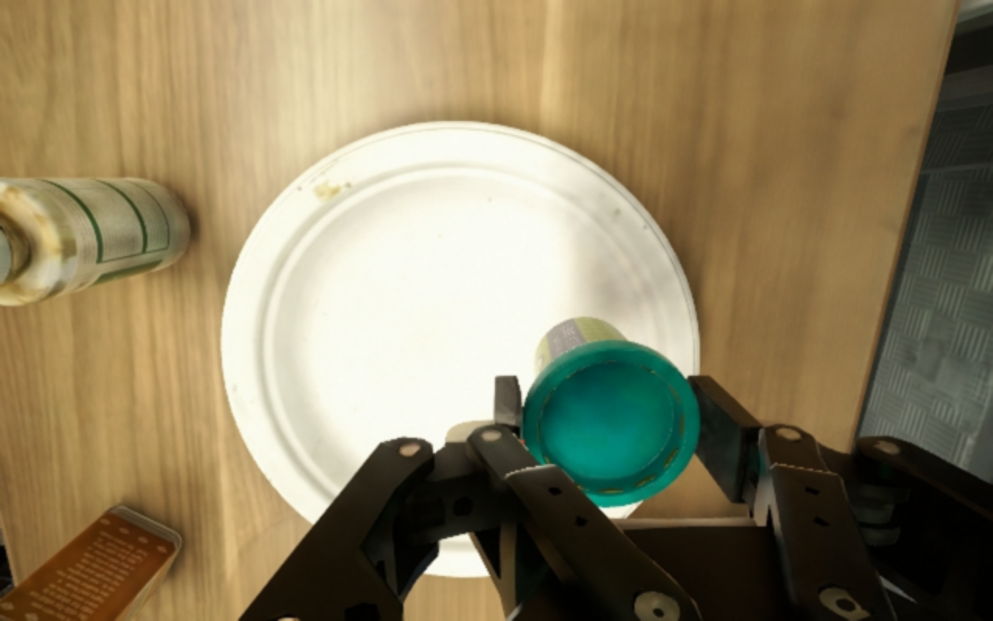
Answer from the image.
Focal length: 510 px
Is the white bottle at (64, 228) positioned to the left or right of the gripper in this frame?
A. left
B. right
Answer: A.
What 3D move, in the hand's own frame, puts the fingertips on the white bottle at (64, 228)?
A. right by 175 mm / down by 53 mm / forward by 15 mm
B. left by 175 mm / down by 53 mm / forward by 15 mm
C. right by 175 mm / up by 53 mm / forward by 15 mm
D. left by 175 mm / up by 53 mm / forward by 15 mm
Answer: D.
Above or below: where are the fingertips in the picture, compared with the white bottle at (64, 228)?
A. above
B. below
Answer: B.
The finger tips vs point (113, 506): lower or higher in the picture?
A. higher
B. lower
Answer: A.
